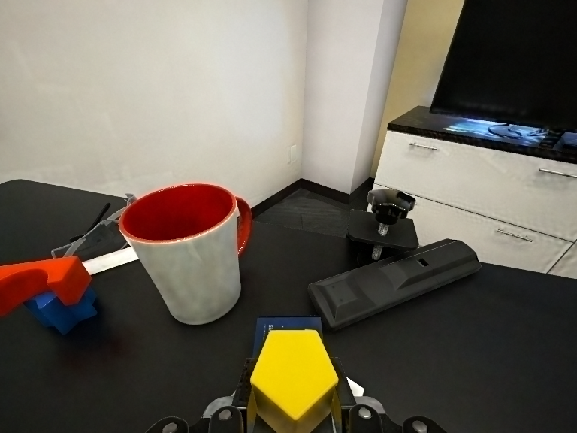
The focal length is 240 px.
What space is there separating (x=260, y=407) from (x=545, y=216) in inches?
59.94

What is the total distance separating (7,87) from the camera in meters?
0.69

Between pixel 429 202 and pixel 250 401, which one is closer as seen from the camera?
pixel 250 401

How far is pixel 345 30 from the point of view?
56.44 inches

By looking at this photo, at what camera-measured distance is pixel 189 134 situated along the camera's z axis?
1.18 meters

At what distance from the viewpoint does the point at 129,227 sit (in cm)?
19.2

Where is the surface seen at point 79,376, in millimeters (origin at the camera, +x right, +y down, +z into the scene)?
(-168, 129, 194)

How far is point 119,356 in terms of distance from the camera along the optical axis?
0.21 m

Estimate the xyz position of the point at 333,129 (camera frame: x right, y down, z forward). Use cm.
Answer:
(33.1, -63.2, 176.5)

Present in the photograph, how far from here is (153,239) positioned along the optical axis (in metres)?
0.23

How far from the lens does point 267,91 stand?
1.48 meters

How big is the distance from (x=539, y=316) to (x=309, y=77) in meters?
1.81

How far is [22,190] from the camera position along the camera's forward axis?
0.46 meters

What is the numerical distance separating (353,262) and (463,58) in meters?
1.33

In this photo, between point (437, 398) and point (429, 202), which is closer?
point (437, 398)

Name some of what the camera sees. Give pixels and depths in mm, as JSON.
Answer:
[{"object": "white mug", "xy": [174, 227], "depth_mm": 244}, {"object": "black clamp mount", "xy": [389, 211], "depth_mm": 242}, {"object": "arch block", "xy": [19, 289], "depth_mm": 200}, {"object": "yellow block", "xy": [308, 375], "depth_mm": 112}, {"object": "dark slab", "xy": [373, 294], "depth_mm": 240}]

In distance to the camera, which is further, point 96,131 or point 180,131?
point 180,131

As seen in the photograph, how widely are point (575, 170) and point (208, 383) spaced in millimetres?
1475
